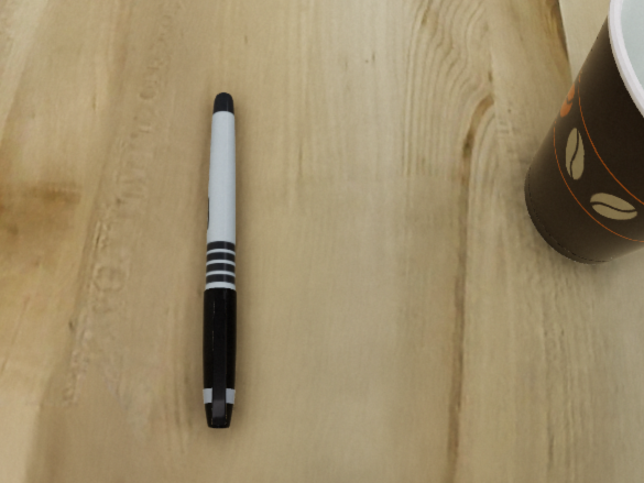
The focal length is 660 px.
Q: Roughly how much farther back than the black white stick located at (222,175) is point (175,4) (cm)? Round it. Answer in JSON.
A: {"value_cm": 4}
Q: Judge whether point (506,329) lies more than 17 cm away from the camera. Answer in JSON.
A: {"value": true}
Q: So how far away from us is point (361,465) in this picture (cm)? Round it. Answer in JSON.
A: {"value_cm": 23}
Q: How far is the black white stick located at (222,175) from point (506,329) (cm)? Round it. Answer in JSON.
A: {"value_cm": 13}
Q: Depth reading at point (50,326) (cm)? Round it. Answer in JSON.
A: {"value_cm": 23}
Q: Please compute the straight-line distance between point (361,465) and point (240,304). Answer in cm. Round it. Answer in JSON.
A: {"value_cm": 7}
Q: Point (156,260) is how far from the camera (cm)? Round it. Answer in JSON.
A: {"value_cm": 25}
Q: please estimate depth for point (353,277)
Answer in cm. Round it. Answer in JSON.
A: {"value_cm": 25}
